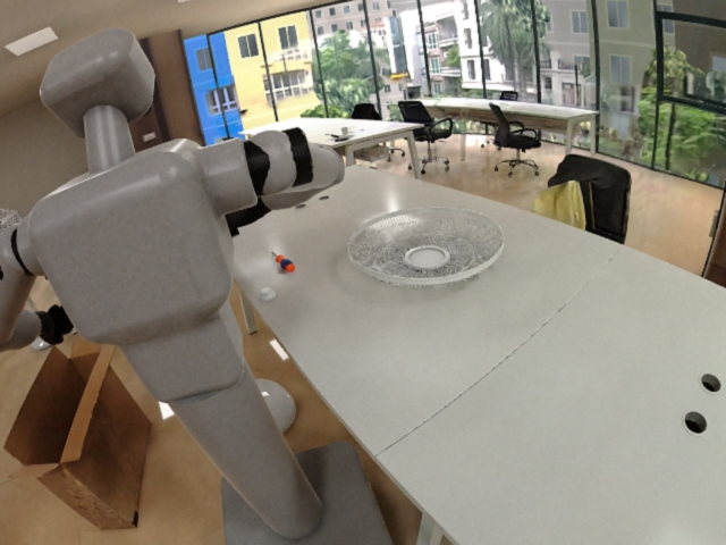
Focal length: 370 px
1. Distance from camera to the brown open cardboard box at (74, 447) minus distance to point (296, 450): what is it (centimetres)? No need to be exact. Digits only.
-54
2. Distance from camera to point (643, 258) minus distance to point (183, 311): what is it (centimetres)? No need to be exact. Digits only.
46
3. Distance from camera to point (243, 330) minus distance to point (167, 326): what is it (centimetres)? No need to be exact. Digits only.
171
